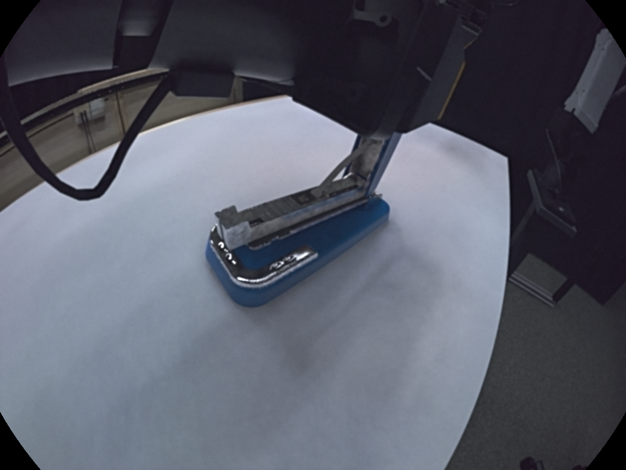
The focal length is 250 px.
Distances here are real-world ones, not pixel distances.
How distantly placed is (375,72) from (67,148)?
4.912 ft

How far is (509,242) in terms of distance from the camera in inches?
16.01

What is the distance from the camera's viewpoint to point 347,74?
2.38 inches

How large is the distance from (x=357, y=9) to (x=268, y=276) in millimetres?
117

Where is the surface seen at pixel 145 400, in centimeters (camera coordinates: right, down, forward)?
(-7.8, 7.7, 7.8)

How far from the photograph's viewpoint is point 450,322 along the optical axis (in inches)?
4.91

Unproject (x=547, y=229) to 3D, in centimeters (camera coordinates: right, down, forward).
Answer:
(142.0, -3.4, 102.3)

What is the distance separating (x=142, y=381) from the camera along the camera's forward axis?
0.278 feet

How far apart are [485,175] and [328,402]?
14.24 inches

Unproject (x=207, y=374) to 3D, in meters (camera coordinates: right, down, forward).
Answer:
(-0.049, 0.065, 0.095)

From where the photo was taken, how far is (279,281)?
0.126 metres

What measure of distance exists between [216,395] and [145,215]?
0.514 ft

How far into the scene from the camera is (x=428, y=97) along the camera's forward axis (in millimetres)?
81

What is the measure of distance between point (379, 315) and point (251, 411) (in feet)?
0.270

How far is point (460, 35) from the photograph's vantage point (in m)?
0.066

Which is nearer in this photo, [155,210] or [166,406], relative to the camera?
[166,406]

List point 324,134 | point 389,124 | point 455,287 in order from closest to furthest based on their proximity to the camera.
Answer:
point 389,124 < point 455,287 < point 324,134

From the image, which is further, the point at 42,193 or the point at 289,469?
the point at 42,193

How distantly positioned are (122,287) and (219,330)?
75 mm

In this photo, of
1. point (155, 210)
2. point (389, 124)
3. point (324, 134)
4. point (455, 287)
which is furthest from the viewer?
point (324, 134)

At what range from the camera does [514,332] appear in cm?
77.0

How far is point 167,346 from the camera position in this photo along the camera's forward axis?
102 mm
